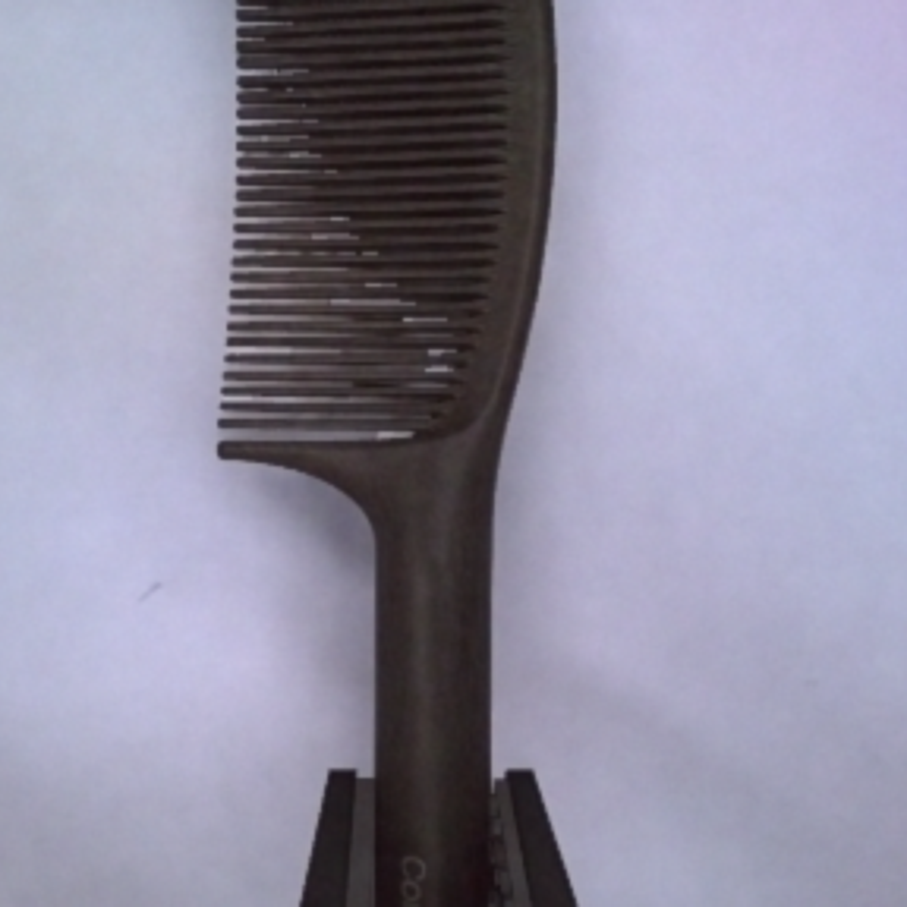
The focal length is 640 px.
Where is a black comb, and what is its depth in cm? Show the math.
Location: (426, 114)
Endpoints: (217, 442), (500, 455)
Span in the image = √((500 − 217)² + (455 − 442)²) = 283 px
Real span ≈ 4.5 cm
Depth = focal length × real span / span in the image = 640 × 4.5 / 283 = 10.2 cm
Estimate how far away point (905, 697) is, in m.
0.142
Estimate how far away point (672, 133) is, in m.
0.135
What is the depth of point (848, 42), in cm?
13.3
